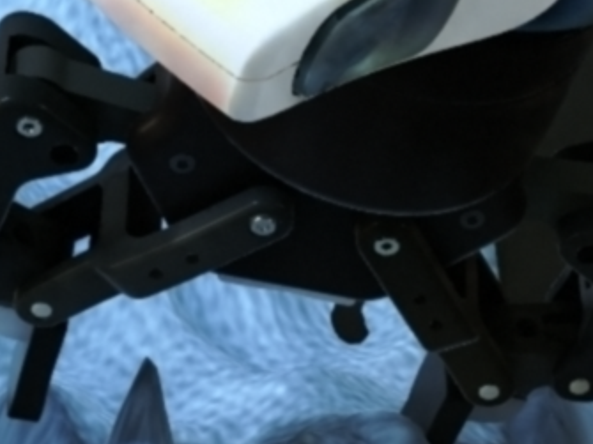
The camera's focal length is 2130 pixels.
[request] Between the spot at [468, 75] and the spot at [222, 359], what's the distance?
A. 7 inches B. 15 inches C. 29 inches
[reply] A. 7 inches
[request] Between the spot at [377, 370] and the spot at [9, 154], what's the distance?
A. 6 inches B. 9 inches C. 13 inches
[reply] A. 6 inches
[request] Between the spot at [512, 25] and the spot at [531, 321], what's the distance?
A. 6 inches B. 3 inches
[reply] A. 6 inches
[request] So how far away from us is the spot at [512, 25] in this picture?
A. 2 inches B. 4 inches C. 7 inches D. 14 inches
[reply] D. 14 inches
